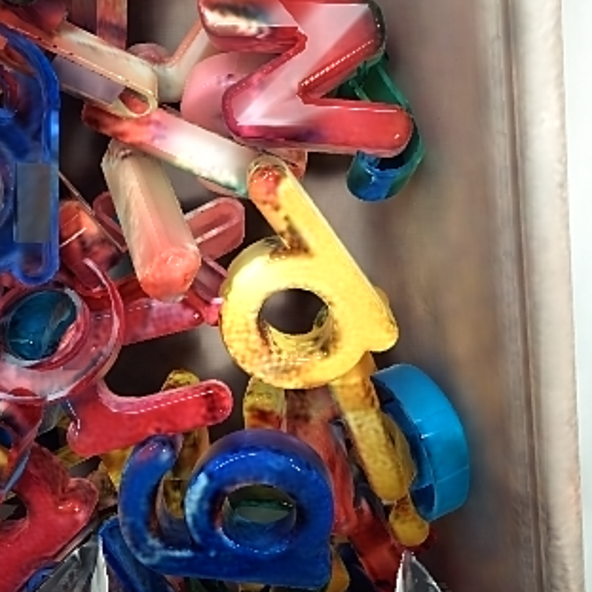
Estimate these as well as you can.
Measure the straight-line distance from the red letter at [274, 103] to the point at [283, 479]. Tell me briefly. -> I'd say 5.3 cm.
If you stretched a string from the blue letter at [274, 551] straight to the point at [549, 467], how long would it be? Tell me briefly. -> 4.3 cm or so.
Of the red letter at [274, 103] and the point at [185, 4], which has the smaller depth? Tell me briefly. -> the red letter at [274, 103]
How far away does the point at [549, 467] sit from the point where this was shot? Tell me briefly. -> 9.4 cm from the camera.
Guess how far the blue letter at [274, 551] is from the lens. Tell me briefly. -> The depth is 11.5 cm.
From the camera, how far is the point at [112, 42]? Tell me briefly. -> Estimated at 11.0 cm.
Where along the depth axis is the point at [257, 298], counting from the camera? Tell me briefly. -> It's about 10.9 cm away.
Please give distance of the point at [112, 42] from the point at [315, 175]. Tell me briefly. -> They're about 3.9 cm apart.
